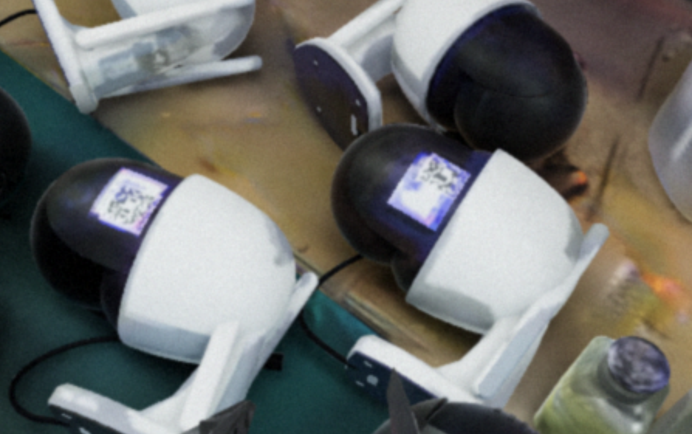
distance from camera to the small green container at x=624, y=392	0.395 metres
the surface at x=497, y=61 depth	0.496 metres
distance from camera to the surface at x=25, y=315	0.477 metres
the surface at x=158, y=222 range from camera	0.398 metres
